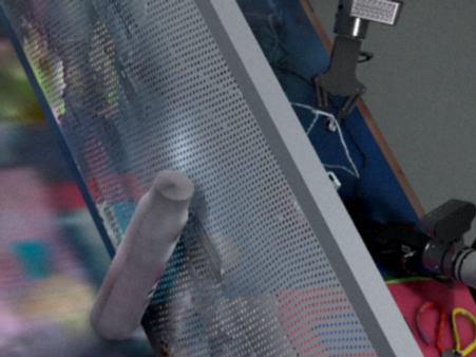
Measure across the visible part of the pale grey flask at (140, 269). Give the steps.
Physical span ≈ 7.5 cm
Endpoints: (114, 258), (159, 278)
Apparent span = √((159 - 114)² + (278 - 258)²) = 49 px
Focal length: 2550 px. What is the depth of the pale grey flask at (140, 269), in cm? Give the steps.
Depth = focal length · physical span / apparent span = 2550 · 7.5 / 49 = 390.3 cm
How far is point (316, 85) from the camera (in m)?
4.216
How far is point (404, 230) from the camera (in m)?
4.208
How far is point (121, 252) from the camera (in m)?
3.845
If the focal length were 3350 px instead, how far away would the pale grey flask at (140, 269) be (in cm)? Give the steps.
Depth = focal length · physical span / apparent span = 3350 · 7.5 / 49 = 512.8 cm
